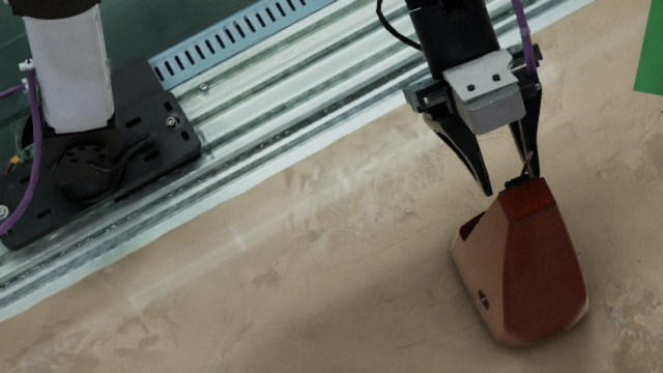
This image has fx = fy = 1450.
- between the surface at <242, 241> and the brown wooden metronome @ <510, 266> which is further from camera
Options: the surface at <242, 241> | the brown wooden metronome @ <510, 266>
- the surface at <242, 241>
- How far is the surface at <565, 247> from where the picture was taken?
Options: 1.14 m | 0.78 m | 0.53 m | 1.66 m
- 1.14 m
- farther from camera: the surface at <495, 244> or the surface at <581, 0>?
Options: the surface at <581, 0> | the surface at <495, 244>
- the surface at <581, 0>
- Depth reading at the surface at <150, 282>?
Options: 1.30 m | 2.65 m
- 1.30 m
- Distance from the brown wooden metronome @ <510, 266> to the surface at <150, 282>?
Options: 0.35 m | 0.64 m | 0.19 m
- 0.35 m
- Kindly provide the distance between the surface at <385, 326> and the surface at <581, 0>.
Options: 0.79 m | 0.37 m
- 0.37 m
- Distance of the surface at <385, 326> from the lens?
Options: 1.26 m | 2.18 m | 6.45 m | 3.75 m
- 1.26 m
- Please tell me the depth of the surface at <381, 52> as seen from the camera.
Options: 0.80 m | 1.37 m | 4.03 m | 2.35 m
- 1.37 m
